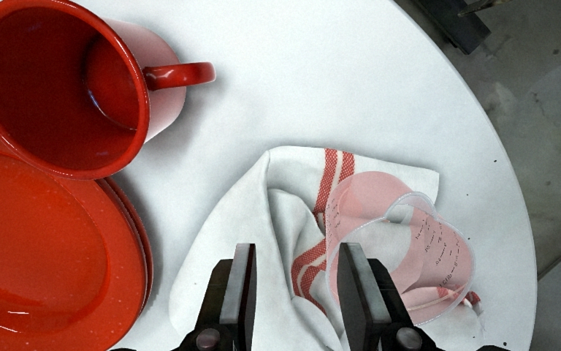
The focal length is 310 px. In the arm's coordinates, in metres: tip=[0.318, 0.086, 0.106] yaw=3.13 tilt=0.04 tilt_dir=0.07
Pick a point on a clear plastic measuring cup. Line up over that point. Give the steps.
Clear plastic measuring cup: at (427, 293)
Going straight down, the gripper lands at: (295, 154)
Error right in the image: about 0.087 m
Error up in the image: about -0.073 m
Image right, in the arm's axes = (cos(yaw), sin(yaw)) = (cos(3.13), sin(3.13)) = (-1.000, 0.012)
Image up, in the arm's axes = (-sin(yaw), cos(yaw)) = (-0.012, -1.000)
Move = error right * image right + error up * image up = 0.087 * (-1.000, 0.012) + (-0.073) * (-0.012, -1.000) = (-0.086, 0.074) m
Goal = tip + move = (0.318, 0.086) + (-0.086, 0.074) = (0.232, 0.160) m
Distance to move = sqrt((-0.086)^2 + 0.074^2) = 0.113 m
Lined up already (within 0.02 m)? 0.113 >= 0.02, so no
